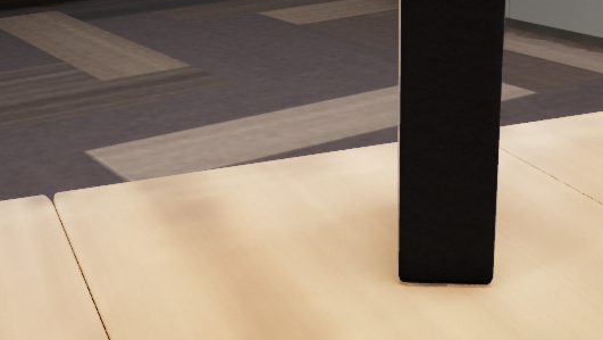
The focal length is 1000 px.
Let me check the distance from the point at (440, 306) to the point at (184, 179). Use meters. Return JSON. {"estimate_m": 0.116}
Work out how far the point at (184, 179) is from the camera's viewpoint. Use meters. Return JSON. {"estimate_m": 0.323}
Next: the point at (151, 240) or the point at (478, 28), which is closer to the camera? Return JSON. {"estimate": "point at (478, 28)"}
